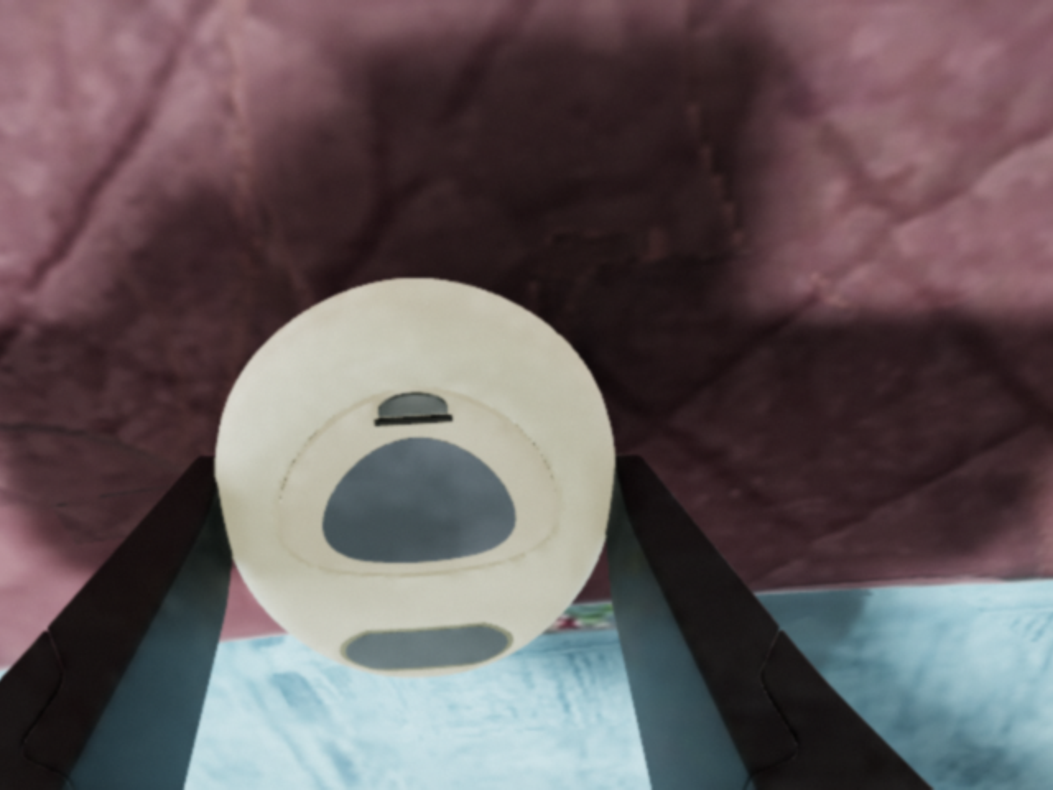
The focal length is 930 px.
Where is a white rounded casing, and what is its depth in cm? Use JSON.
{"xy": [436, 474], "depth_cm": 11.4}
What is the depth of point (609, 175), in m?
0.137
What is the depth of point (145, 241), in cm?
14.2
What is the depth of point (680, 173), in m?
0.137
